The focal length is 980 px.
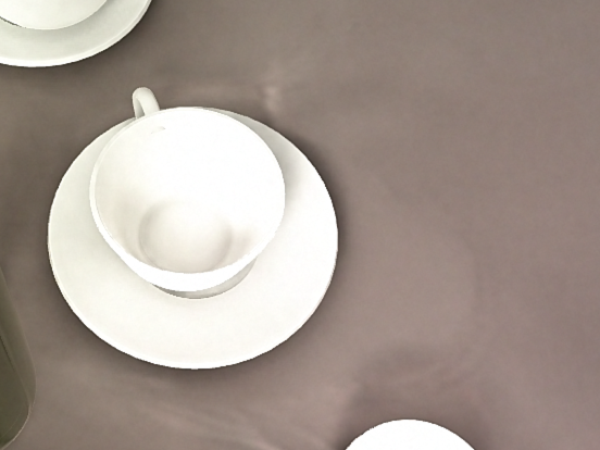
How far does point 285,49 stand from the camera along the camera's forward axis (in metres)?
0.573

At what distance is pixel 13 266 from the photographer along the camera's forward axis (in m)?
0.491

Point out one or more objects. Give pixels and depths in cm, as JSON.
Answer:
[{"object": "white cup", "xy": [183, 171], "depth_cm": 50.1}]

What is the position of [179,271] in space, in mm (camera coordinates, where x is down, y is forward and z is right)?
(23, 489, -60)

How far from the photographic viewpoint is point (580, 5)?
0.617 meters

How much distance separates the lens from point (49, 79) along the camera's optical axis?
0.543m

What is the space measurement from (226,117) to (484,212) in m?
0.160

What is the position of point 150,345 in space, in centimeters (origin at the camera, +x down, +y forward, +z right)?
(5.7, 46.2, -7.1)

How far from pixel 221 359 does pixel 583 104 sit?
0.274 m

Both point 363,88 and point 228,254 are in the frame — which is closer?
point 228,254

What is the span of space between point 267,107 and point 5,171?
14.8cm

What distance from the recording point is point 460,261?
526 mm

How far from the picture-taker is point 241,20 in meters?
0.578

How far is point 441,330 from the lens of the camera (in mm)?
506

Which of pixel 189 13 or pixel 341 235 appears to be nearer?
pixel 341 235

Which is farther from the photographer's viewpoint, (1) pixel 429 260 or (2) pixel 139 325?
(1) pixel 429 260

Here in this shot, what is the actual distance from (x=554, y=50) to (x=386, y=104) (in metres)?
0.117

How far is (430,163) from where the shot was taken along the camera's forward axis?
55.1cm
